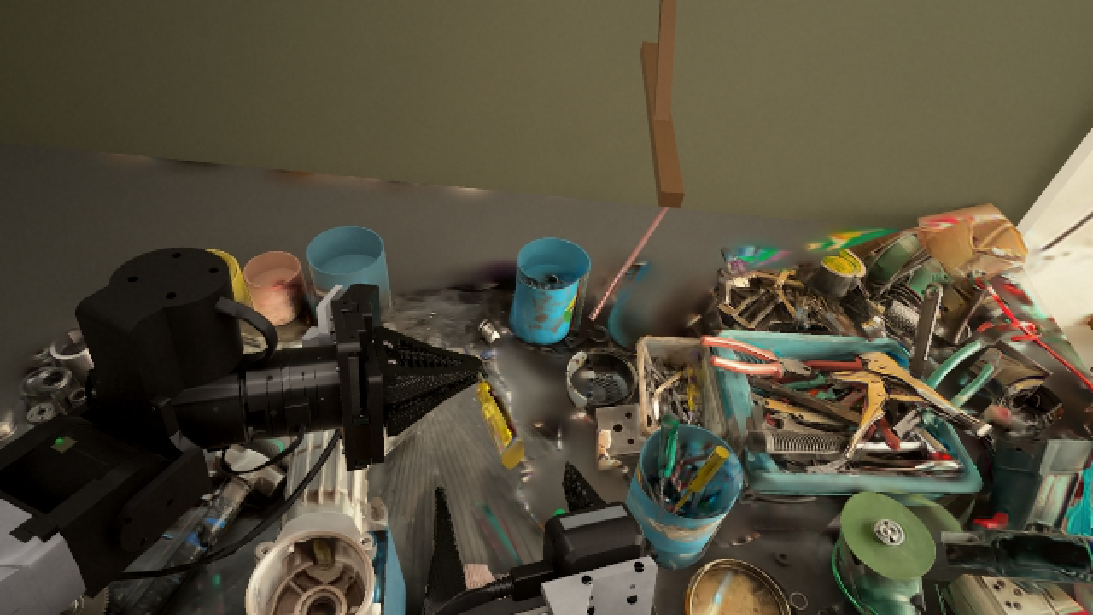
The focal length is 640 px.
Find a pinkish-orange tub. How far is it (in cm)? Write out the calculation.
Position in the image: (275, 270)
Endpoints: (265, 253), (289, 322)
Span in the image = √((289 - 265)² + (322 - 253)²) = 73 px
True span ≈ 10.7 cm
Distance = focal length × true span / span in the image = 640 × 10.7 / 73 = 93.8 cm
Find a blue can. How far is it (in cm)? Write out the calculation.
Position in the image: (540, 311)
Endpoints: (547, 344), (556, 239)
Span in the image = √((556 - 547)² + (344 - 239)²) = 105 px
True span ≈ 15.7 cm
Distance = focal length × true span / span in the image = 640 × 15.7 / 105 = 95.7 cm
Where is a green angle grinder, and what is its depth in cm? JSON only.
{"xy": [876, 538], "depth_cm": 68.1}
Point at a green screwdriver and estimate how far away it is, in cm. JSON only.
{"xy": [666, 431], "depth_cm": 67.6}
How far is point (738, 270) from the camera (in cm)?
103.3
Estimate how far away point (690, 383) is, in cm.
89.2
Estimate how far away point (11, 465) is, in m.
0.32
